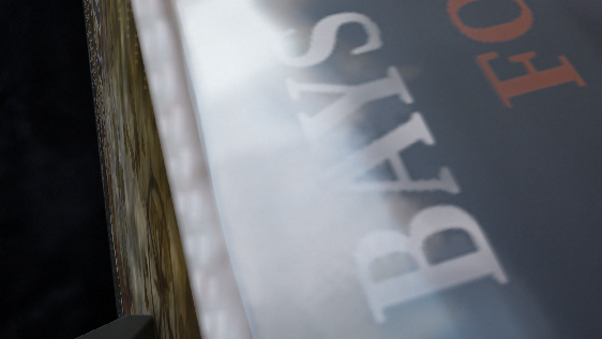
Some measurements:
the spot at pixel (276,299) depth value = 68mm
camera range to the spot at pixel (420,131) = 79mm
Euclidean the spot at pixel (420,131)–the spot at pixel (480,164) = 7mm
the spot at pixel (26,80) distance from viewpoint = 309mm
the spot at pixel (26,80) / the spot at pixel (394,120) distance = 253mm
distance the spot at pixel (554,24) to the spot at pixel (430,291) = 35mm
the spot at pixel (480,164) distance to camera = 75mm
